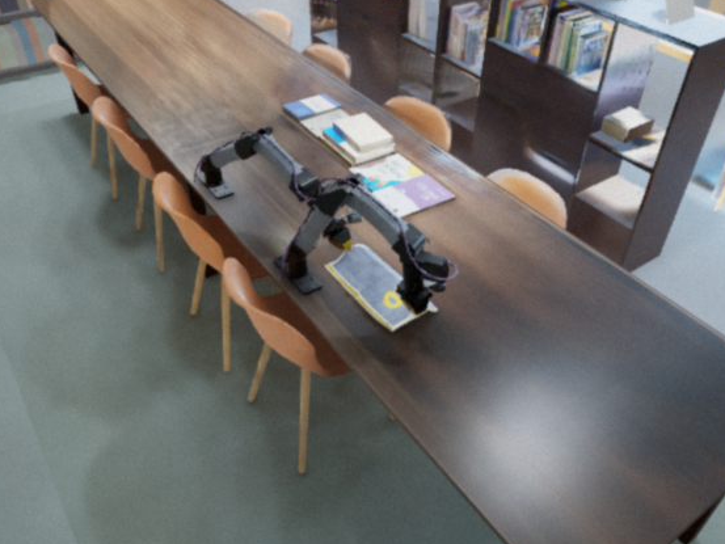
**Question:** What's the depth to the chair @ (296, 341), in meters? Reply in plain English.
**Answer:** Close to 1.92 m.

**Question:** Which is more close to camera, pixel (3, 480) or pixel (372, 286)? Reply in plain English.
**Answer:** Pixel (372, 286) is closest.

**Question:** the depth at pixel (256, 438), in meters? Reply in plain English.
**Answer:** Roughly 2.49 m from the viewpoint.

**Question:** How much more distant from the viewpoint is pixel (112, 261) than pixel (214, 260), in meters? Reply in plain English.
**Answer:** About 0.88 m.

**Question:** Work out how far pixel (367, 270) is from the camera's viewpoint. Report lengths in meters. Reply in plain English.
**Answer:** The depth is 2.04 m.

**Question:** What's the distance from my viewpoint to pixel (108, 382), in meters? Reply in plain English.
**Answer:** Close to 2.69 m.

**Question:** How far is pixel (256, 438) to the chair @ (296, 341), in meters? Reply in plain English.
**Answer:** Around 0.74 m, point to point.

